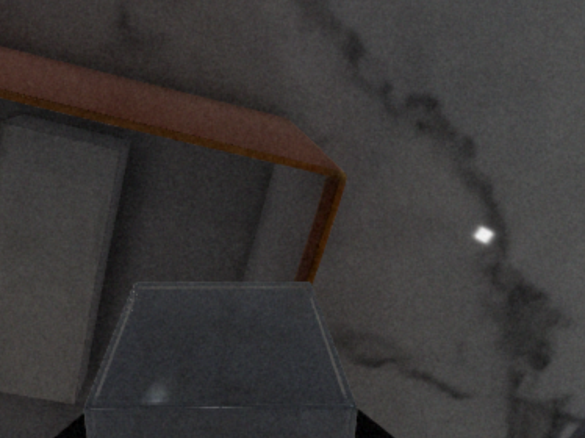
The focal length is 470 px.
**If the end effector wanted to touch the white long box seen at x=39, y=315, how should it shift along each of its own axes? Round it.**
You'd move 0.09 meters to the left, 0.05 meters down and 0.12 meters forward.

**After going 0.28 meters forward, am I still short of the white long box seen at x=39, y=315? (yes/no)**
no

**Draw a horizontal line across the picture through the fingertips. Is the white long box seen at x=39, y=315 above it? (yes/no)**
Yes.

